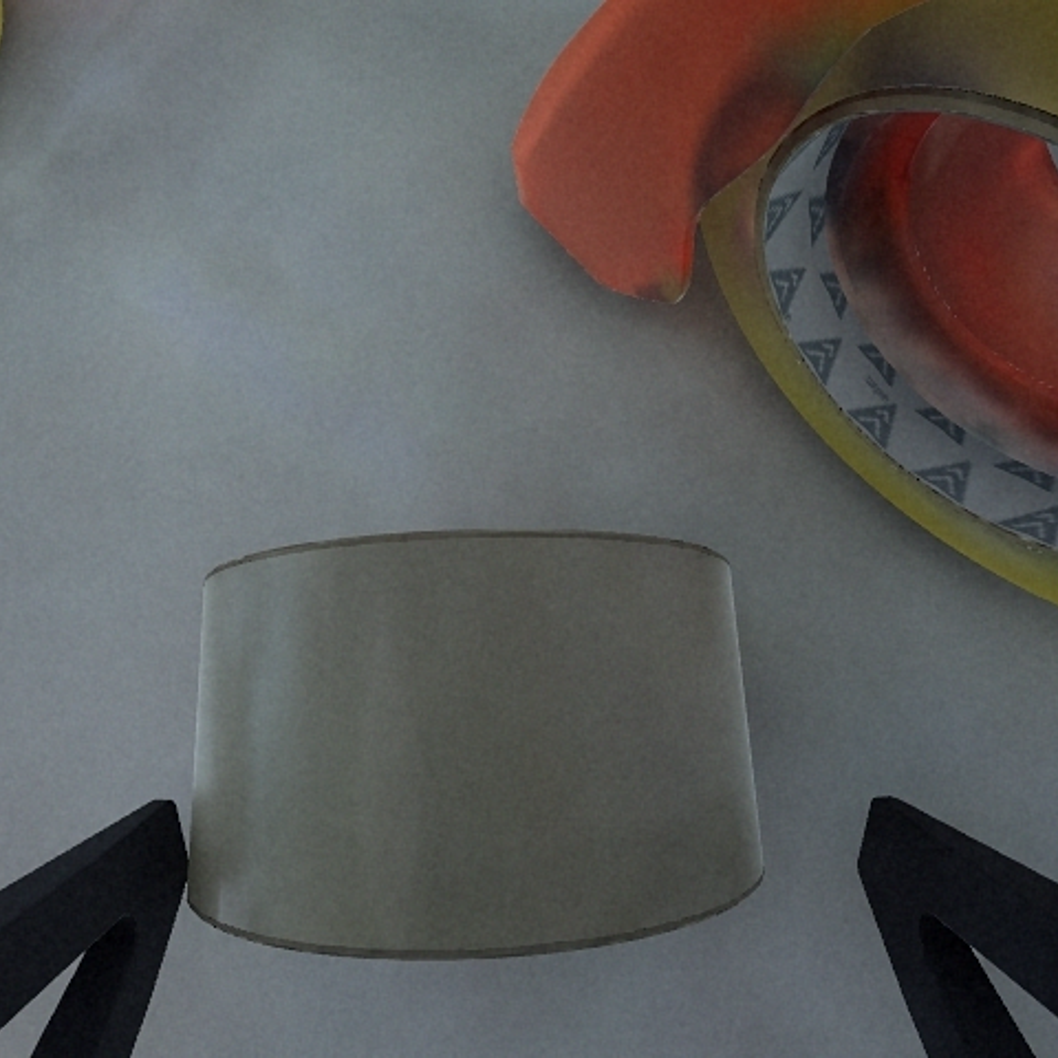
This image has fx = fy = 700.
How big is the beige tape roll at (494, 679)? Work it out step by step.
Physical span ≈ 7.2 cm
Edges: (196, 745), (748, 745)
Span in pixels = 748 - 196 = 552 px
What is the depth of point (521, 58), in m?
0.198
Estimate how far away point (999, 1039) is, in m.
0.081
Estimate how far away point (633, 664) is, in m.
0.083
